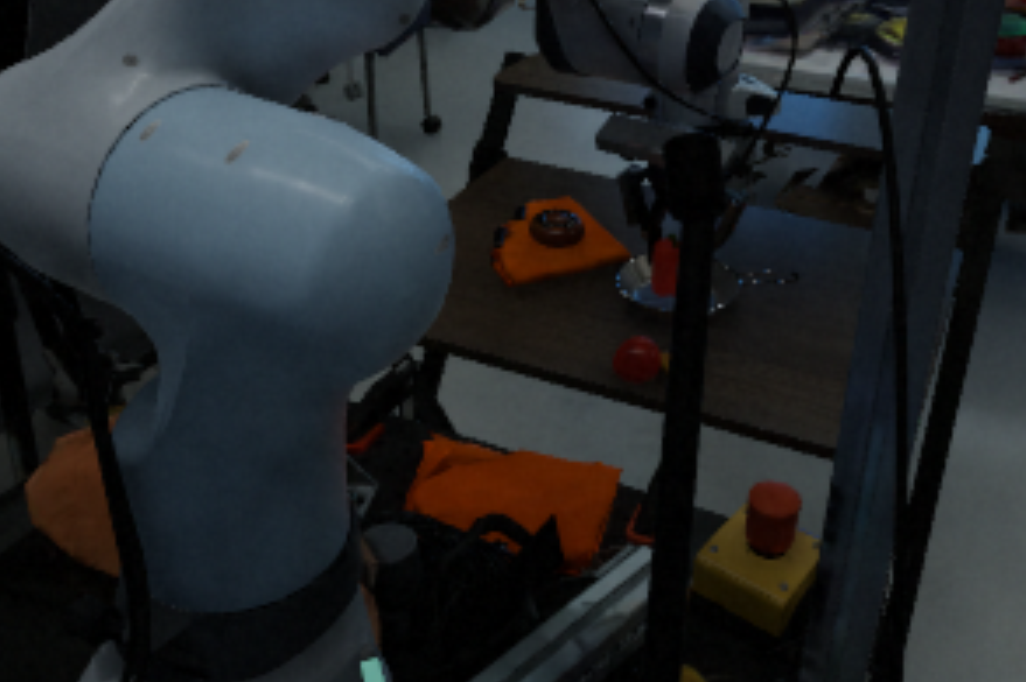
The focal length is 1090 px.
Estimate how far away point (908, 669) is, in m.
1.629
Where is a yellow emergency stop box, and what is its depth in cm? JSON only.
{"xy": [768, 592], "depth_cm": 74.2}
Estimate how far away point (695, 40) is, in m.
0.930
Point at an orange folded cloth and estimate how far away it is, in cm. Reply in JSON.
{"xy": [513, 264], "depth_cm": 122.3}
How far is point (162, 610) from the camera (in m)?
0.528
